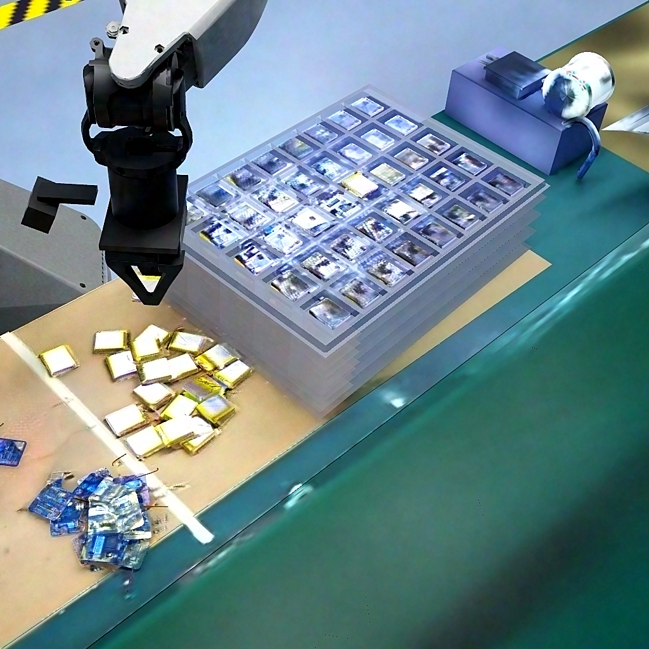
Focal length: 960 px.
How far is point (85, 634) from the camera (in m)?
0.795
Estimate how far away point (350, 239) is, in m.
1.000
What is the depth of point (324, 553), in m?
0.865
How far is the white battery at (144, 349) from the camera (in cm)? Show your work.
Actual size ≈ 3.2 cm
Edge pixels: (131, 353), (160, 345)
Apparent size = √((160 − 131)² + (353 − 345)²) = 30 px
Depth = focal length × actual size ÷ apparent size = 960 × 3.2 ÷ 30 = 102.4 cm
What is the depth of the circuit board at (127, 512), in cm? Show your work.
Actual size ≈ 3.2 cm
Edge pixels: (123, 495), (132, 529)
Apparent size = √((132 − 123)² + (529 − 495)²) = 35 px
Depth = focal length × actual size ÷ apparent size = 960 × 3.2 ÷ 35 = 87.8 cm
